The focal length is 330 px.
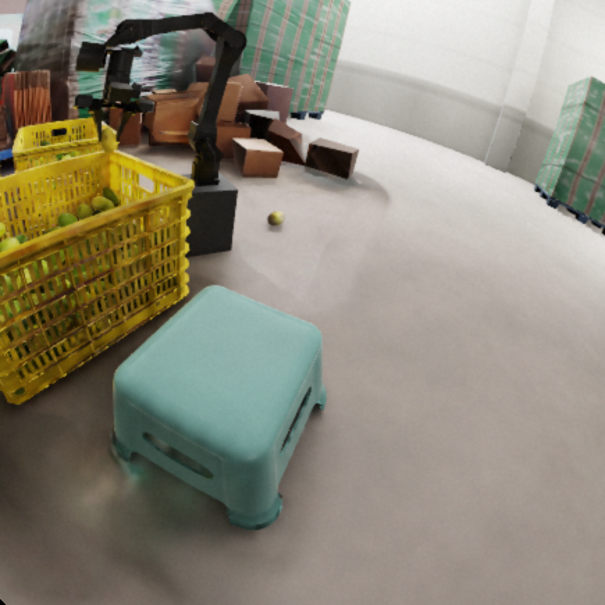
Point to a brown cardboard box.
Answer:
(246, 152)

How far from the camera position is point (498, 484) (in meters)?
0.46

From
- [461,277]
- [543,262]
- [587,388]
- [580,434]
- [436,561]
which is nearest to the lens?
[436,561]

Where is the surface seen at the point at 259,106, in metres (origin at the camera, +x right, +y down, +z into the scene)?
(-0.312, -1.323, 1.916)

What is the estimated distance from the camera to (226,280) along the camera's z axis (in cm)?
80.2

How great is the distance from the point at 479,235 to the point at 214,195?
132.4cm

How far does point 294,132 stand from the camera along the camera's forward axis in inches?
71.89

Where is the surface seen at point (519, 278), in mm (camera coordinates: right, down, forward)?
(913, -69, 1159)

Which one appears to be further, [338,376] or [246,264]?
[246,264]

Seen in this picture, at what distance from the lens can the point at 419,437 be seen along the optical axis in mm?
543

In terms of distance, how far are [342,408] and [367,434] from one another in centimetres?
6.8

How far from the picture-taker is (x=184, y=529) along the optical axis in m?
0.35

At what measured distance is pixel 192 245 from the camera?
0.82m

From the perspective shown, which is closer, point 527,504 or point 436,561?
point 436,561

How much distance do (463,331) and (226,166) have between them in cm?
133.3

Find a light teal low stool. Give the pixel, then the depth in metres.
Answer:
(260, 366), 0.395 metres

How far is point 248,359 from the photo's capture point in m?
0.40

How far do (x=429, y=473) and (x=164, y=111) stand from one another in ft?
6.22

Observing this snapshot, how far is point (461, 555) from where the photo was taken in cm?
36.1
